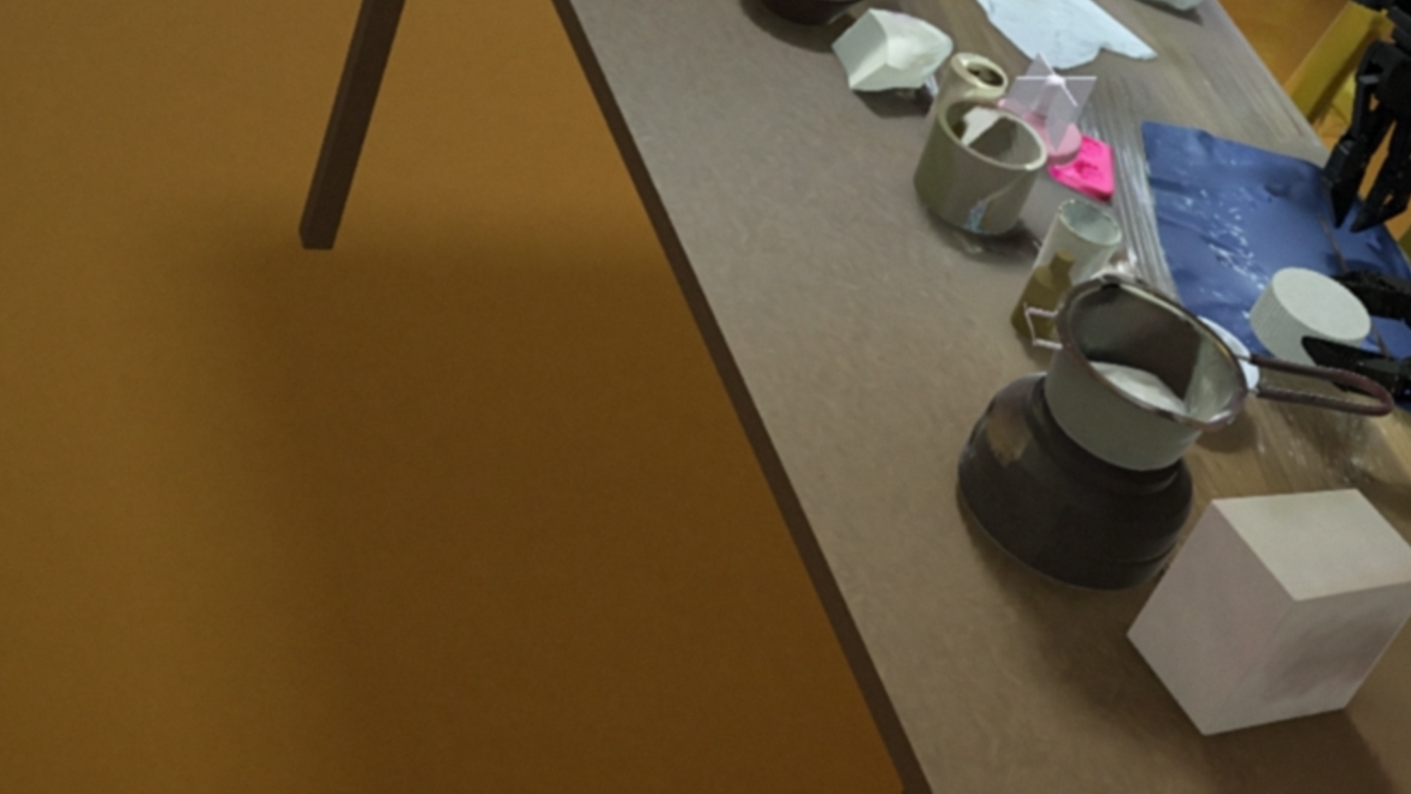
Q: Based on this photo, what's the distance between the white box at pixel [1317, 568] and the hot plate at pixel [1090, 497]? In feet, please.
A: 0.5 ft
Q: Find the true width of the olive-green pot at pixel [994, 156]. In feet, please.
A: 0.3 ft
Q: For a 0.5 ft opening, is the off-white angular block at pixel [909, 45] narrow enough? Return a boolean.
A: True
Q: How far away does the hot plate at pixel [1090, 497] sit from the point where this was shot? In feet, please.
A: 4.6 ft
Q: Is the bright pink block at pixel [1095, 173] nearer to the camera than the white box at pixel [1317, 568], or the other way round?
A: The white box
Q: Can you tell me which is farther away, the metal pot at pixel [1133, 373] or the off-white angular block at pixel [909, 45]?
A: The off-white angular block
